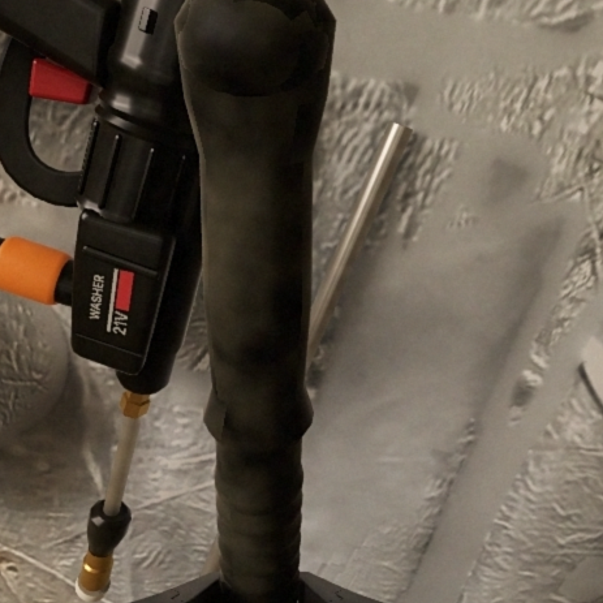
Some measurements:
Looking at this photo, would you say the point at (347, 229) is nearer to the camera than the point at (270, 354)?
nope
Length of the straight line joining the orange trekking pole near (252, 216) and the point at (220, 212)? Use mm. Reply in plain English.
Approximately 7 mm.
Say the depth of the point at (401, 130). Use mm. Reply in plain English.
Depth: 255 mm.
